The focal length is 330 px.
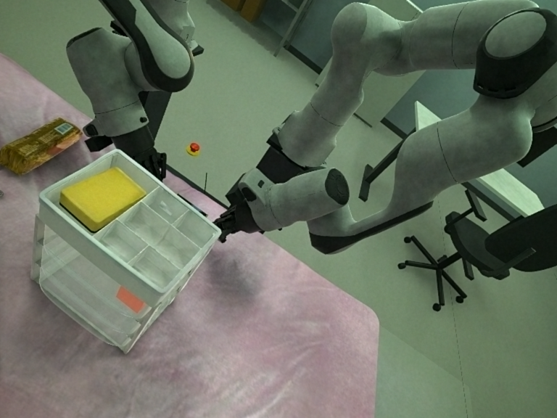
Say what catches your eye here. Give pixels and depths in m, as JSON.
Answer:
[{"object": "gold biscuit packet", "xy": [42, 142], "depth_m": 0.684}]

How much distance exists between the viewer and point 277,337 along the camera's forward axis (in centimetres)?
74.3

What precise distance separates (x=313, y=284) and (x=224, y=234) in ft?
1.102

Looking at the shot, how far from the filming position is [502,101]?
475mm

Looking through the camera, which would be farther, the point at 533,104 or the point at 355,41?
the point at 355,41

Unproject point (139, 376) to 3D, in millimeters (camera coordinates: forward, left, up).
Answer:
(561, 235, -283)

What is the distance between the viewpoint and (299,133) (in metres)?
0.864

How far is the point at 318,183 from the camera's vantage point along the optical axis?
1.910 feet

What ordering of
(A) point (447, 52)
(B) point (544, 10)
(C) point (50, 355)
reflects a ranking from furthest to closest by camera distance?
1. (A) point (447, 52)
2. (C) point (50, 355)
3. (B) point (544, 10)

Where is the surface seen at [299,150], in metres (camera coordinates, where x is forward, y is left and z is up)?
(0.880, -0.055, 0.155)

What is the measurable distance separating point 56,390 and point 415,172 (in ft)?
2.133

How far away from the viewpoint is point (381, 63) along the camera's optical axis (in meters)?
0.722

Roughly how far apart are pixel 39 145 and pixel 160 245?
403 mm

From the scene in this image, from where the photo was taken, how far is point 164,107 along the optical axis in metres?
1.082

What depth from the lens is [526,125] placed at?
1.548 ft

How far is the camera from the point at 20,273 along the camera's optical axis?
56.5 centimetres

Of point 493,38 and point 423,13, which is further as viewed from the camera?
point 423,13

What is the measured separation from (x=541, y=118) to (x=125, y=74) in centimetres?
71.2
